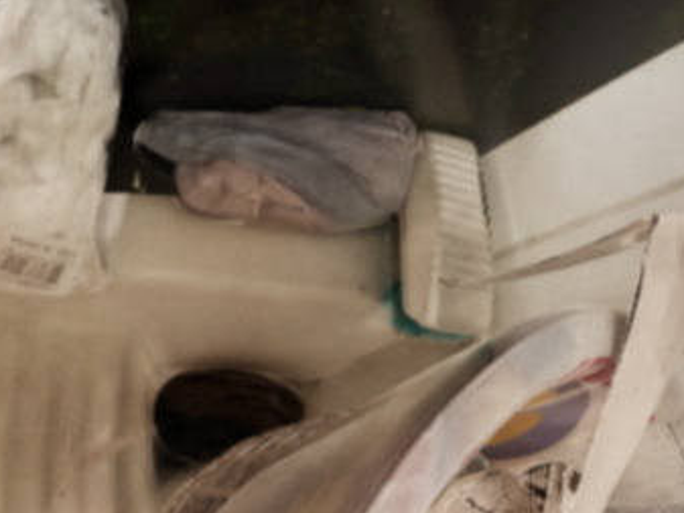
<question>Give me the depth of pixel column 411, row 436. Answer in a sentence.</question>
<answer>The camera is separated from pixel column 411, row 436 by 0.117 m.</answer>
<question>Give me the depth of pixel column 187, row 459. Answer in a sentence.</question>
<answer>The camera is separated from pixel column 187, row 459 by 0.462 m.</answer>
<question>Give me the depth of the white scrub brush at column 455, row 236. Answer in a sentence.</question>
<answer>The camera is separated from the white scrub brush at column 455, row 236 by 0.347 m.</answer>
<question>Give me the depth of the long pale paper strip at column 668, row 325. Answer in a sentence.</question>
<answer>The camera is separated from the long pale paper strip at column 668, row 325 by 0.183 m.</answer>
